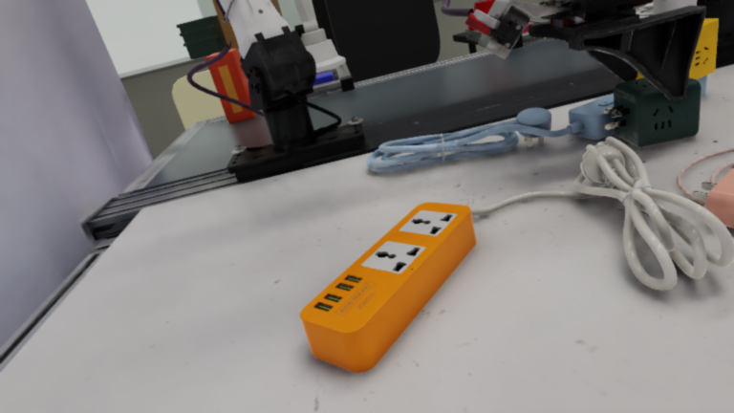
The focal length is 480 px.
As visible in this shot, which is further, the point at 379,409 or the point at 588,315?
the point at 588,315

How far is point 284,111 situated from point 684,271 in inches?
19.58

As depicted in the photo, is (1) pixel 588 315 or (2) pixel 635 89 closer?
(1) pixel 588 315

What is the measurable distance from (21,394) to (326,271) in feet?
0.776

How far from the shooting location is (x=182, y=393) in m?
0.307

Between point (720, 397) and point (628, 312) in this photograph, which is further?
point (628, 312)

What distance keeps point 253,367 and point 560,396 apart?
18.7 cm

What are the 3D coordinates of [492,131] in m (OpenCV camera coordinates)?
(0.137, -0.082, 0.521)

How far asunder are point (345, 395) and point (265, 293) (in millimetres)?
143

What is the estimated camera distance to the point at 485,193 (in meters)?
0.466

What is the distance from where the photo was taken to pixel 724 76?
60.9cm

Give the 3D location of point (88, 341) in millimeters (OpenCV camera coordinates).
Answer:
(-226, 110, 387)

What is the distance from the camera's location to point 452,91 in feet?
2.828

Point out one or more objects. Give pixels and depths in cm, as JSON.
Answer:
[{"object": "orange power strip", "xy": [344, 314], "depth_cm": 29.0}]

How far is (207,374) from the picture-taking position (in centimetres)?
31.8

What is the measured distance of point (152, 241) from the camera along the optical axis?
21.65 inches

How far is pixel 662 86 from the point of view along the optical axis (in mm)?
423

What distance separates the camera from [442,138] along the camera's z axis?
21.89 inches
